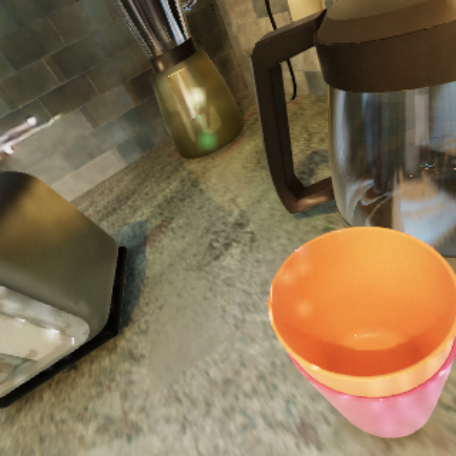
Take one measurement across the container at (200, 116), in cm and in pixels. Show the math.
Actual size ≈ 13.0 cm
Opposite edges: (164, 122), (229, 89)
Apparent size = √((229 − 164)² + (122 − 89)²) = 73 px
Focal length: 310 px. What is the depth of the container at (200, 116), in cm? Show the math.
Distance = focal length × actual size ÷ apparent size = 310 × 13.0 ÷ 73 = 55.2 cm
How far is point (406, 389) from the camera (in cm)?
11.5
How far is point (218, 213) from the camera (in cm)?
41.7
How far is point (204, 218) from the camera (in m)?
0.420
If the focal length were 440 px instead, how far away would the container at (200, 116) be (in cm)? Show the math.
Distance = focal length × actual size ÷ apparent size = 440 × 13.0 ÷ 73 = 78.4 cm
